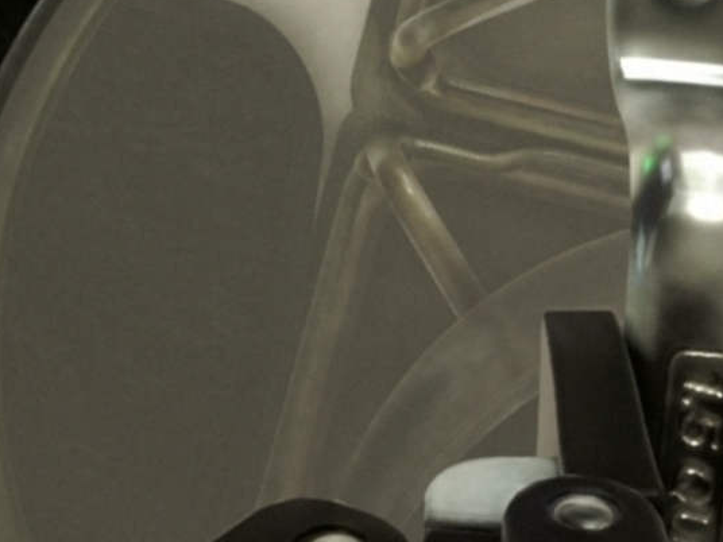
- the camera and point column 29, row 46 less than 9 cm apart?
- no
- the camera and point column 684, row 0 less than 10 cm apart?
- no
- the camera and point column 507, row 527 less than 20 cm apart?
- yes
